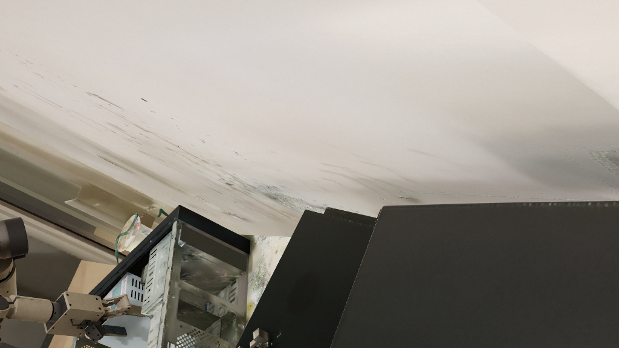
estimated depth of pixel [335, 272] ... 4.4 feet
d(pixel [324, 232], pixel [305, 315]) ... 0.5 feet
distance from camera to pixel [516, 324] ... 2.7 feet
